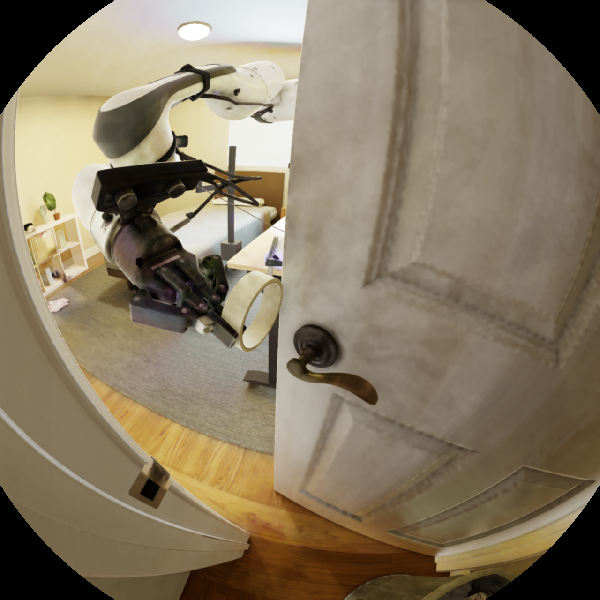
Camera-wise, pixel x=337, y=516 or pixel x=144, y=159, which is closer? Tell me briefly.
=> Closer: pixel x=144, y=159
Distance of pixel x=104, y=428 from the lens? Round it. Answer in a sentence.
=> The camera is 9 centimeters from pixel x=104, y=428.
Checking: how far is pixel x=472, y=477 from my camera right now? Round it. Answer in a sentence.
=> Its depth is about 26 centimeters.
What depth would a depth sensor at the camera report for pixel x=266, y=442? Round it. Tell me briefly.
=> 101 centimeters, roughly.
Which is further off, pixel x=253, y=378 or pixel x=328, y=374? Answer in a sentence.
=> My answer is pixel x=253, y=378.
